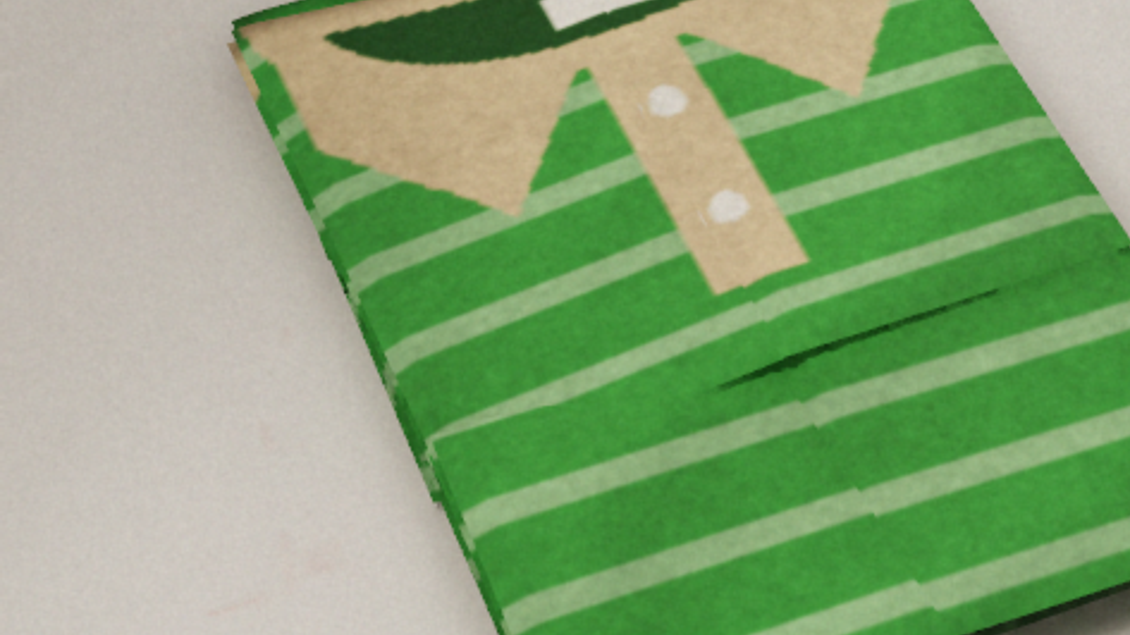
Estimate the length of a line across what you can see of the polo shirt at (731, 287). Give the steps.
Actual size ≈ 16.5 cm
Endpoints: (404, 435), (1062, 139)
Size in the image = √((1062 − 404)² + (435 − 139)²) = 722 px
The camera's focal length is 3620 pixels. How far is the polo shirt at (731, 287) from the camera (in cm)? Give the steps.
Depth = focal length × actual size ÷ size in the image = 3620 × 16.5 ÷ 722 = 82.7 cm
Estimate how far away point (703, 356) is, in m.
0.790
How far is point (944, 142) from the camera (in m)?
0.837
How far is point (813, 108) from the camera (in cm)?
84.3
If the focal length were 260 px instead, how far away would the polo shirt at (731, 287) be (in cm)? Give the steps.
Depth = focal length × actual size ÷ size in the image = 260 × 16.5 ÷ 722 = 5.9 cm
